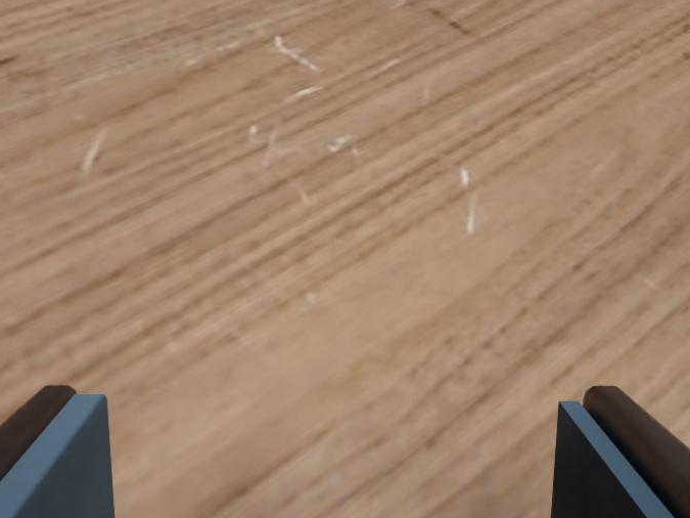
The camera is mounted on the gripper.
Operator: What's nearer the camera in this picture, the spot at pixel (476,102) or the spot at pixel (131,159)?
Robot: the spot at pixel (131,159)
Operator: Find the distance between the spot at pixel (112,163) and the camera. Give it in inches.
Robot: 7.6 in
Operator: How far does the spot at pixel (486,297) lie from the point of view of this shot in inches?
Robot: 7.0 in
Operator: Which is further into the scene, the spot at pixel (683,52) or the spot at pixel (434,406)?
Robot: the spot at pixel (683,52)
Operator: Camera distance of the spot at pixel (513,5) in inches?
Robot: 10.7 in
